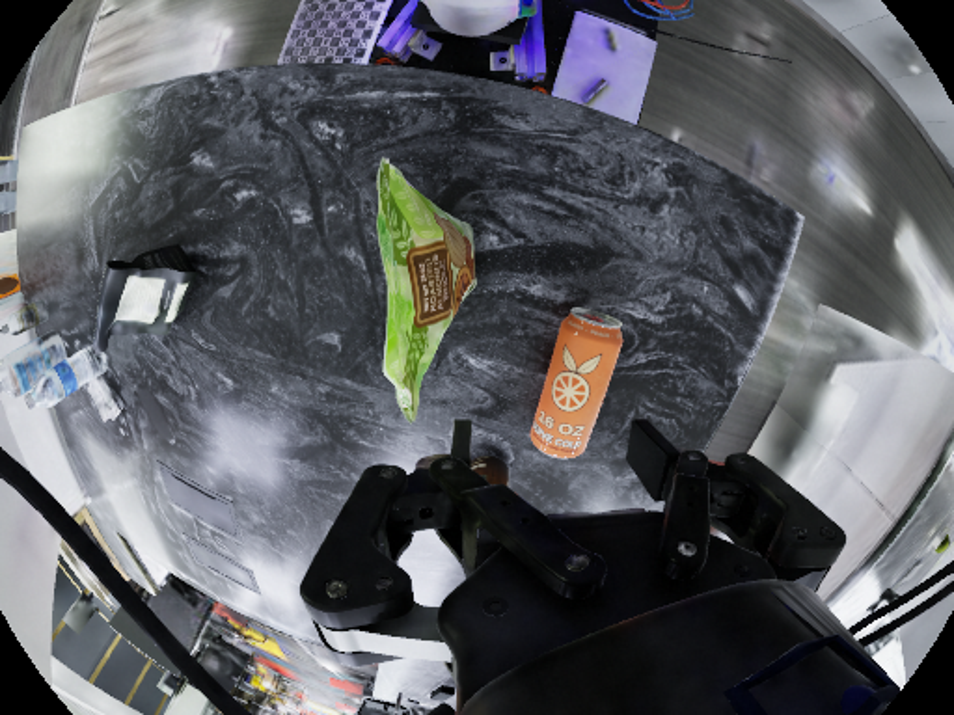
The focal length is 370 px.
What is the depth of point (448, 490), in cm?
10.2
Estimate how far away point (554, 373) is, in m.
0.37
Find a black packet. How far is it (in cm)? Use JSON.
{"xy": [159, 291], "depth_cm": 36.3}
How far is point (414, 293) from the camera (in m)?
0.25
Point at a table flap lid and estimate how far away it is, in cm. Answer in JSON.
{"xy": [213, 514], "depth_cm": 59.6}
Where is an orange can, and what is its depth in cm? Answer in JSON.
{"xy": [586, 367], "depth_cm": 34.4}
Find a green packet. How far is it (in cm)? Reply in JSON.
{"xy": [429, 267], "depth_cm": 25.9}
